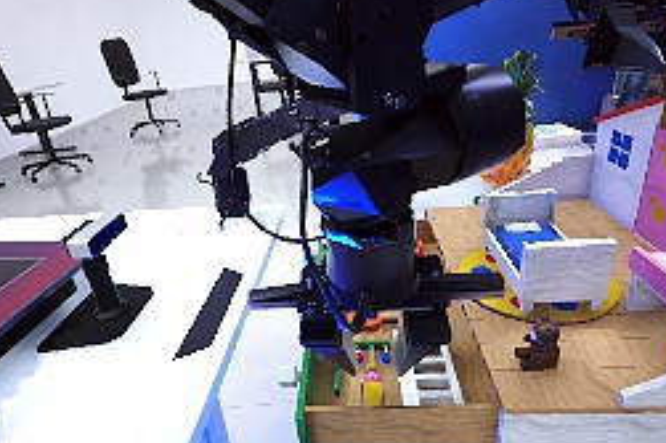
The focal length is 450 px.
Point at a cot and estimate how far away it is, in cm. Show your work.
Location: (550, 258)
Opposite edges: (491, 252), (617, 247)
Span in the image = √((617 − 491)² + (252 − 247)²) = 126 px
Actual span ≈ 10.1 cm
Depth = focal length × actual span / span in the image = 450 × 10.1 / 126 = 36.1 cm
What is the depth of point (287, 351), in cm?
157.7
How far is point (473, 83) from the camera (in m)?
0.235
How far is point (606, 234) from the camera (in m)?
0.478
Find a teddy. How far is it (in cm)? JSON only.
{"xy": [545, 346], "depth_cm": 30.7}
